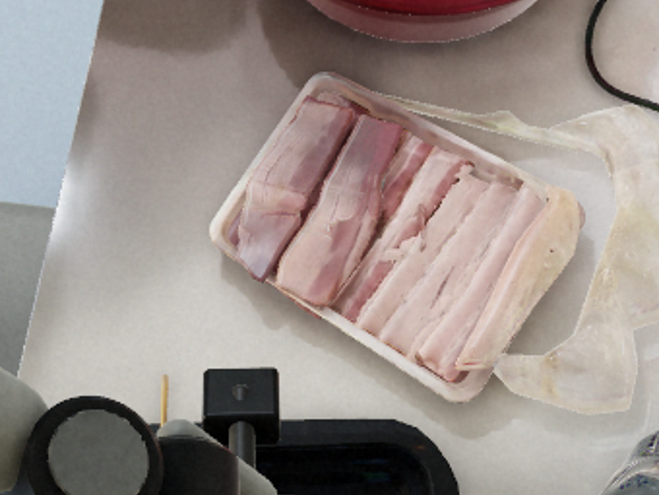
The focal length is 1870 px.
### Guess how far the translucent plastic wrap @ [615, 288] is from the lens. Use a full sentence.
Seen from the camera, the translucent plastic wrap @ [615, 288] lies at a depth of 4.0 feet.

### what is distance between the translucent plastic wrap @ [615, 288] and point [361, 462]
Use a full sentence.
The 3D distance between the translucent plastic wrap @ [615, 288] and point [361, 462] comes to 0.7 feet.

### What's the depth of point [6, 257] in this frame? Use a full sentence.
The camera sees point [6, 257] at a depth of 6.7 feet.

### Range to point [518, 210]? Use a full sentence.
The camera depth at point [518, 210] is 4.1 feet.

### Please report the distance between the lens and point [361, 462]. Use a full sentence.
The camera depth at point [361, 462] is 3.8 feet.

